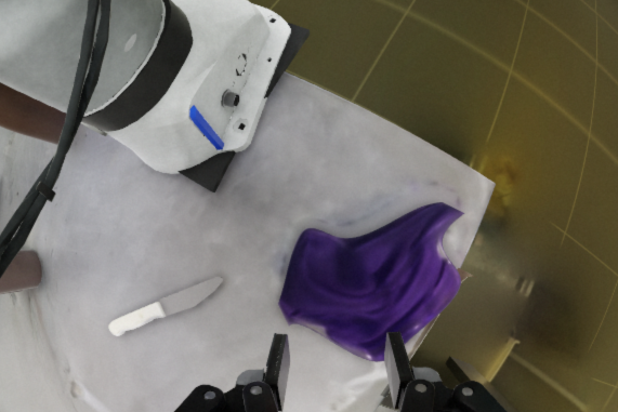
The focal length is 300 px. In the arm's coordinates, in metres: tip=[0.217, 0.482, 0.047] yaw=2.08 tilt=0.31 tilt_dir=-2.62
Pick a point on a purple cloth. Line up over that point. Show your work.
Purple cloth: at (393, 268)
Going straight down, the gripper lands at: (335, 295)
Gap right in the image ≈ 0.053 m
Gap up in the image ≈ 0.024 m
Image right, in the arm's axes = (cos(yaw), sin(yaw)) = (cos(2.08), sin(2.08)) = (-0.487, 0.873)
Image up, in the arm's axes = (-sin(yaw), cos(yaw)) = (-0.873, -0.487)
Move = gap right · image right + gap up · image up = 0.053 · (-0.487, 0.873) + 0.024 · (-0.873, -0.487) = (-0.047, 0.035) m
Target = tip + move = (0.217, 0.482) + (-0.047, 0.035) = (0.170, 0.517) m
Distance to move = √((-0.047)² + 0.035²) = 0.059 m
Lined up before moving (within 0.02 m)? 0.059 ≥ 0.02, so no
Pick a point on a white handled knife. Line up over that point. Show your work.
White handled knife: at (202, 292)
Going straight down, the gripper lands at: (335, 295)
Gap right in the image ≈ -0.132 m
Gap up in the image ≈ -0.004 m
Image right, in the arm's axes = (cos(yaw), sin(yaw)) = (cos(2.08), sin(2.08)) = (-0.487, 0.873)
Image up, in the arm's axes = (-sin(yaw), cos(yaw)) = (-0.873, -0.487)
Move = gap right · image right + gap up · image up = -0.132 · (-0.487, 0.873) + (-0.004) · (-0.873, -0.487) = (0.068, -0.113) m
Target = tip + move = (0.217, 0.482) + (0.068, -0.113) = (0.285, 0.369) m
Distance to move = √(0.068² + (-0.113)²) = 0.132 m
Lined up before moving (within 0.02 m)? 0.132 ≥ 0.02, so no
